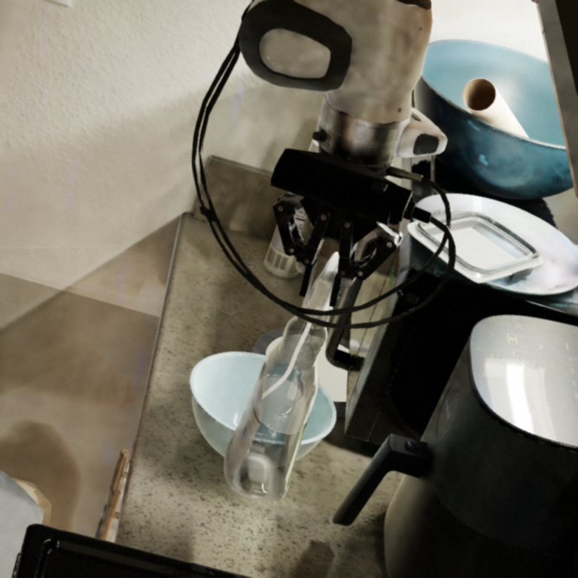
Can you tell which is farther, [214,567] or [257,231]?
[257,231]

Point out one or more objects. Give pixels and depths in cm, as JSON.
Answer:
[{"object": "clear rectangular container", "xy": [482, 266], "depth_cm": 216.2}, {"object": "clear spray bottle", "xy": [251, 471], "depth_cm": 194.4}]

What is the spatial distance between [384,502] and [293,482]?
0.12 meters

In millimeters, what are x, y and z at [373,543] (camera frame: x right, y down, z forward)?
(100, 301, 2139)

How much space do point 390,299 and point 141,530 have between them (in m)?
0.42

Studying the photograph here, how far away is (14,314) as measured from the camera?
279.8cm

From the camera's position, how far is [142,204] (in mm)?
2691

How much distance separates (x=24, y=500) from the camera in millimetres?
2792

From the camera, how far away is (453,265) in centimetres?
173.5

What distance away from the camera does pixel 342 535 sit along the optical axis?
7.000ft

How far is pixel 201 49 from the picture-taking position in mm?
2563

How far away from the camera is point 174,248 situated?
2.62m

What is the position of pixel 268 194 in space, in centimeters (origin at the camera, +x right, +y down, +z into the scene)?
(-3.0, -13.9, 265.3)

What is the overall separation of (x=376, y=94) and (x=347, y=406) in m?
0.64

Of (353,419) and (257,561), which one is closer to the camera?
(257,561)

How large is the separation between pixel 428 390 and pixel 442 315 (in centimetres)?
10.9

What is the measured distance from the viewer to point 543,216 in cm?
237.1

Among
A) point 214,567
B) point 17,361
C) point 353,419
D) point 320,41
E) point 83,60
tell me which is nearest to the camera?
point 320,41
